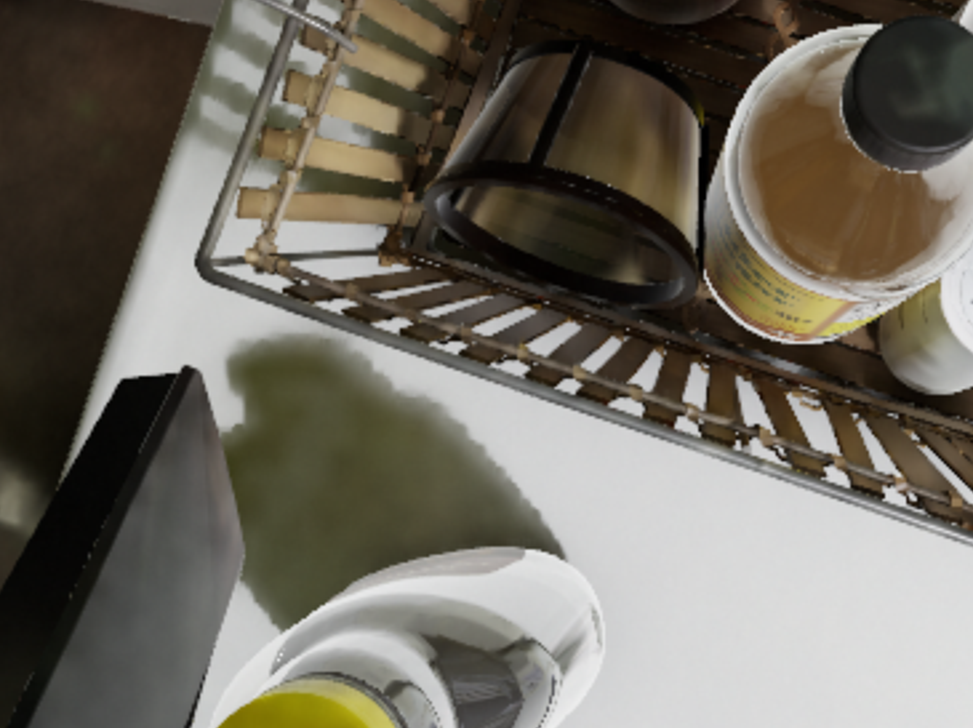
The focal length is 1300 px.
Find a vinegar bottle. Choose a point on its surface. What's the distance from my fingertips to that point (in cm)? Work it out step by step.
Where the fingertips would meet: pixel (608, 412), depth ≈ 11.5 cm
Vinegar bottle: pixel (793, 204), depth ≈ 30.6 cm
Ahead = object depth - fingertip depth = 30.6 - 11.5 = 19.1 cm
Right of the fingertips ≈ 4.3 cm
Down from the fingertips ≈ -3.5 cm
Distance = sqrt(ahead^2 + right^2 + down^2) = sqrt(19.1^2 + 4.3^2 + (-3.5)^2) = 19.9 cm
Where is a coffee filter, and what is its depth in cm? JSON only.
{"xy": [537, 201], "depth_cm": 44.7}
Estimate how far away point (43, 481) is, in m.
1.350
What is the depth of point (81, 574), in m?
0.084
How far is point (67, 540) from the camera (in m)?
0.087
